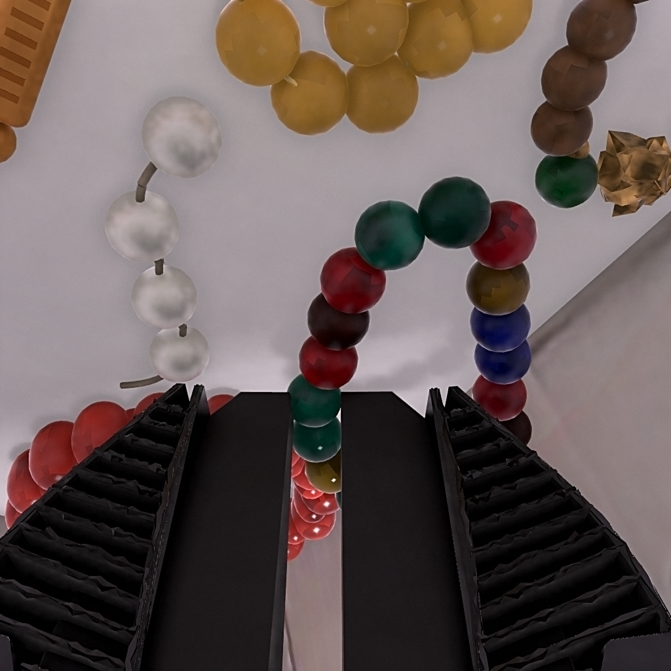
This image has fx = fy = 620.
Does the spot at pixel (175, 636) lie beyond 0.06 m of the camera? Return JSON. Answer: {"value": true}
By how much does the camera's distance to the spot at pixel (654, 282) exceed its distance to the white bead jewellery at (167, 125), in m? Return JSON. Answer: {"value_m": 0.040}
Please compare the spot at pixel (471, 373) and the spot at pixel (127, 316) and say which is nearer to the camera. Return JSON. Answer: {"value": "spot at pixel (127, 316)"}
Which one is more distant from the lens: the spot at pixel (181, 347) or the spot at pixel (397, 254)? Return JSON. Answer: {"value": "spot at pixel (181, 347)"}
Is the spot at pixel (559, 637) further back in the scene than the multicolour bead bracelet at (331, 351)? Return JSON. Answer: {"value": false}
